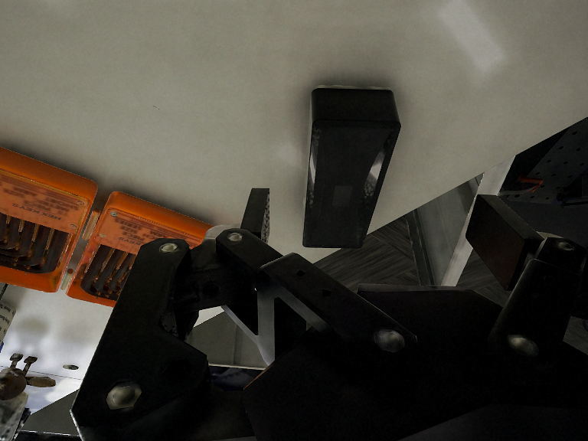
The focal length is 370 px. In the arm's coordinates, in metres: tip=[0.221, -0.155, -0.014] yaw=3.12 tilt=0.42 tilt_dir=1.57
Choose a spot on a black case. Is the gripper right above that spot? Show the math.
Black case: pixel (341, 151)
Going straight down, the gripper lands at: (355, 131)
Gap right in the picture: about -0.007 m
Gap up in the picture: about -0.015 m
Picture right, in the arm's axes = (cos(yaw), sin(yaw)) = (cos(3.12), sin(3.12)) = (-1.000, 0.022)
Picture up, in the arm's axes = (-sin(yaw), cos(yaw)) = (-0.022, -1.000)
Move = gap right * picture right + gap up * picture up = -0.007 * (-1.000, 0.022) + (-0.015) * (-0.022, -1.000) = (0.007, 0.015) m
New position = tip + move = (0.221, -0.155) + (0.007, 0.015) = (0.228, -0.140) m
Distance to move = sqrt(0.007^2 + 0.015^2) = 0.017 m
Lined up (within 0.02 m)? 0.017 < 0.02, so yes
